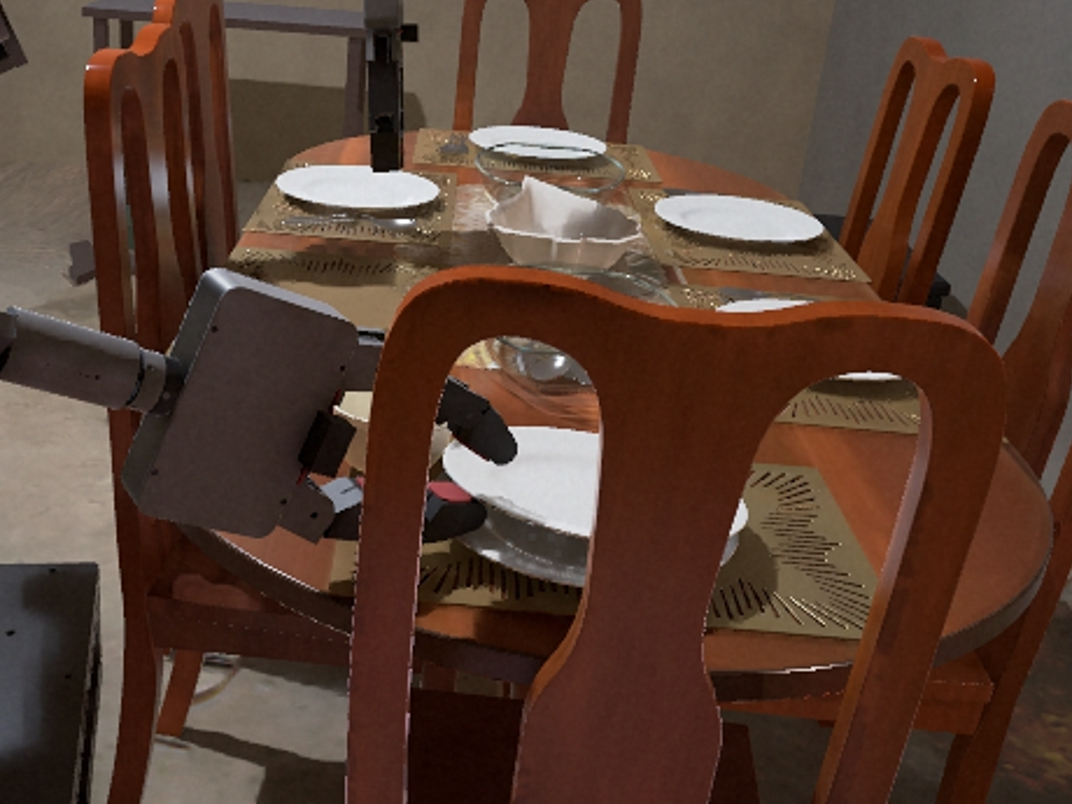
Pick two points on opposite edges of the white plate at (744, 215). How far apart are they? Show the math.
Real size: about 25.7 cm
Edges: (655, 208), (822, 232)
Size in the image = sqrt((822 - 655)^2 + (232 - 208)^2) = 169 px
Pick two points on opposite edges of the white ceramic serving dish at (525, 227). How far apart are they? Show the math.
Real size: about 19.8 cm
Edges: (494, 208), (622, 256)
Size in the image = sqrt((622 - 494)^2 + (256 - 208)^2) = 137 px
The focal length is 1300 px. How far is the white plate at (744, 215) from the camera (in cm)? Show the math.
Depth = focal length * real size / size in the image = 1300 * 25.7 / 169 = 197.7 cm
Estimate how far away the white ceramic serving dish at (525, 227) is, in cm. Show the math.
Depth = focal length * real size / size in the image = 1300 * 19.8 / 137 = 187.9 cm
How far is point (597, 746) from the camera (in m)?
0.91
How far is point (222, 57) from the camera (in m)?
2.17
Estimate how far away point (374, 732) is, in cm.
92.2
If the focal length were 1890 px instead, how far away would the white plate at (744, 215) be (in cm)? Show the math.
Depth = focal length * real size / size in the image = 1890 * 25.7 / 169 = 287.4 cm
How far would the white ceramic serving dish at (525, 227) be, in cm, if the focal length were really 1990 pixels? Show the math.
Depth = focal length * real size / size in the image = 1990 * 19.8 / 137 = 287.6 cm
